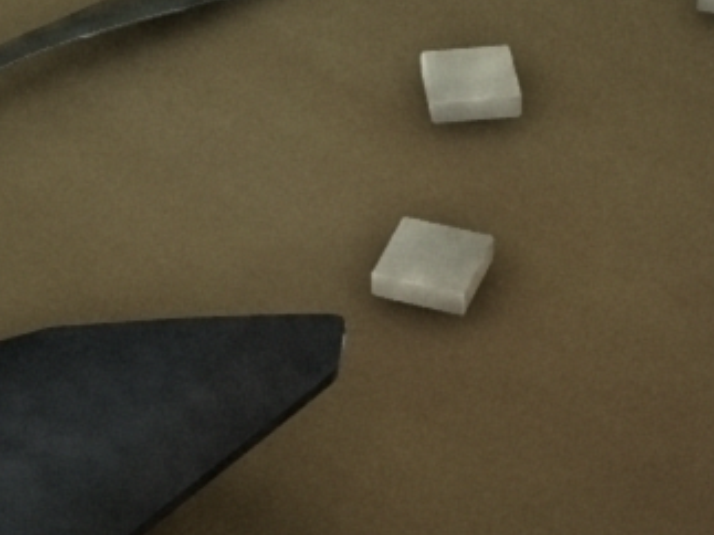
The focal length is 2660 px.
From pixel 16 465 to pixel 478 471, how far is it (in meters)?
0.087

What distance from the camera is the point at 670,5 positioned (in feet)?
1.922

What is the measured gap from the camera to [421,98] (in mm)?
561

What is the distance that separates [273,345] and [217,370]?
1.0 cm

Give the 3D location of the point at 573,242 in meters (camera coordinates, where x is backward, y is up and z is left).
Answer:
(-0.524, 0.005, -0.043)

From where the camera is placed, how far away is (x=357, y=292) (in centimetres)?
51.4

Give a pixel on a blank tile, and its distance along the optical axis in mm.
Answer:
(416, 261), 511 mm

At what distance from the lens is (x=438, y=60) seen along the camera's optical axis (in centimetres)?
56.1

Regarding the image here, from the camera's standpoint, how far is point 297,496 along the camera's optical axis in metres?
0.472

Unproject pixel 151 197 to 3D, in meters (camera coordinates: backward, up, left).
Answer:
(-0.537, 0.014, 0.042)

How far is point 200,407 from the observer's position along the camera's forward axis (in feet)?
1.414

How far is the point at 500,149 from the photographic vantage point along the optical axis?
0.547 meters

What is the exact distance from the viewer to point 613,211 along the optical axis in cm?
53.1
